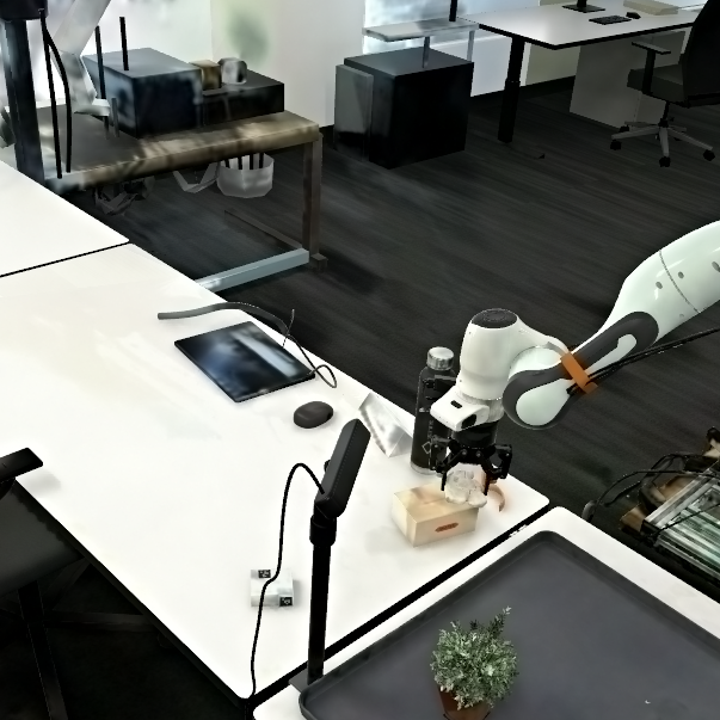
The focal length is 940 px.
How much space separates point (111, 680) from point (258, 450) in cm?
77.5

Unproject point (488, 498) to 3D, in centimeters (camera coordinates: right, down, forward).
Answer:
(25.7, 27.6, 184.7)

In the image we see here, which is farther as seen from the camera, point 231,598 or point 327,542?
point 231,598

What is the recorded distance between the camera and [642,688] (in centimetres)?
143.0

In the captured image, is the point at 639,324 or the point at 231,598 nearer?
the point at 639,324

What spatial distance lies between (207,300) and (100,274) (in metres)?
0.319

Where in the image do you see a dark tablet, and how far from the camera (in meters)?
[247,374], 2.182 meters

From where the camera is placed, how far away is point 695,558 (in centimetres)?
176.0

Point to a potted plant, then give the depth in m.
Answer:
(460, 678), 1.305 m

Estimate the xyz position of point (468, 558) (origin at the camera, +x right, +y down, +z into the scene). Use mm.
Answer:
(200, 365, 1700)

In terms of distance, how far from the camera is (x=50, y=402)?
81.00 inches

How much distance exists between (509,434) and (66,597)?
155.7cm

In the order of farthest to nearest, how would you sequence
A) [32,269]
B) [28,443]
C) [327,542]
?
[32,269] → [28,443] → [327,542]

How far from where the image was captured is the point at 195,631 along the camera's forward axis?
151.2 cm

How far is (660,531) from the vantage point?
1794mm

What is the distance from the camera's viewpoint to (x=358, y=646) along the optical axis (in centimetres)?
148.6

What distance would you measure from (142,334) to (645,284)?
1.351 m

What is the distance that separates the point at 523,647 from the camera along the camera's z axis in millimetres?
1494

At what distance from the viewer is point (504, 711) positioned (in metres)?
1.381
